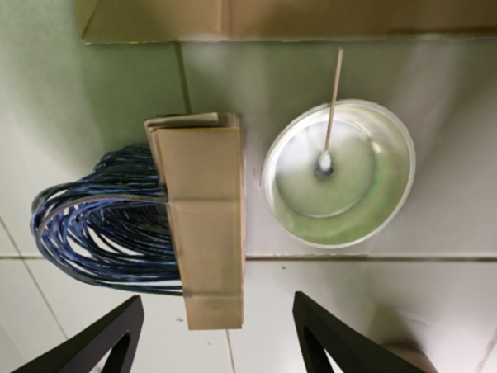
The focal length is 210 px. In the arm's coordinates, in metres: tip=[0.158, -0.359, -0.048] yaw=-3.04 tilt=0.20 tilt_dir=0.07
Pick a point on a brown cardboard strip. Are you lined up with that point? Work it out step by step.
Brown cardboard strip: at (189, 157)
Spot straight below the gripper: (234, 251)
Gap right in the image ≈ -0.025 m
Gap up in the image ≈ 0.063 m
Image right, in the arm's axes = (cos(yaw), sin(yaw)) = (cos(-3.04), sin(-3.04)) = (-0.995, -0.101)
Image up, in the arm's axes = (-sin(yaw), cos(yaw)) = (0.101, -0.995)
Move = gap right × image right + gap up × image up = -0.025 × (-0.995, -0.101) + 0.063 × (0.101, -0.995) = (0.031, -0.060) m
Goal = tip + move = (0.158, -0.359) + (0.031, -0.060) = (0.189, -0.419) m
Length of the move = √(0.031² + (-0.060)²) = 0.068 m
Lined up (within 0.02 m)? 0.068 ≥ 0.02, so no
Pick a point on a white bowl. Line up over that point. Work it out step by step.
White bowl: at (357, 165)
Spot straight below the gripper: (234, 251)
Gap right in the image ≈ 0.094 m
Gap up in the image ≈ 0.047 m
Image right, in the arm's axes = (cos(yaw), sin(yaw)) = (cos(-3.04), sin(-3.04)) = (-0.995, -0.101)
Image up, in the arm's axes = (-sin(yaw), cos(yaw)) = (0.101, -0.995)
Move = gap right × image right + gap up × image up = 0.094 × (-0.995, -0.101) + 0.047 × (0.101, -0.995) = (-0.089, -0.056) m
Goal = tip + move = (0.158, -0.359) + (-0.089, -0.056) = (0.069, -0.415) m
Length of the move = √((-0.089)² + (-0.056)²) = 0.105 m
Lined up before the move (within 0.02 m)? 0.105 ≥ 0.02, so no
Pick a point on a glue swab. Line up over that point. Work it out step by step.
Glue swab: at (321, 172)
Spot straight below the gripper: (234, 251)
Gap right in the image ≈ 0.064 m
Gap up in the image ≈ 0.043 m
Image right, in the arm's axes = (cos(yaw), sin(yaw)) = (cos(-3.04), sin(-3.04)) = (-0.995, -0.101)
Image up, in the arm's axes = (-sin(yaw), cos(yaw)) = (0.101, -0.995)
Move = gap right × image right + gap up × image up = 0.064 × (-0.995, -0.101) + 0.043 × (0.101, -0.995) = (-0.059, -0.049) m
Goal = tip + move = (0.158, -0.359) + (-0.059, -0.049) = (0.099, -0.408) m
Length of the move = √((-0.059)² + (-0.049)²) = 0.077 m
Lined up before the move (within 0.02 m)? 0.077 ≥ 0.02, so no
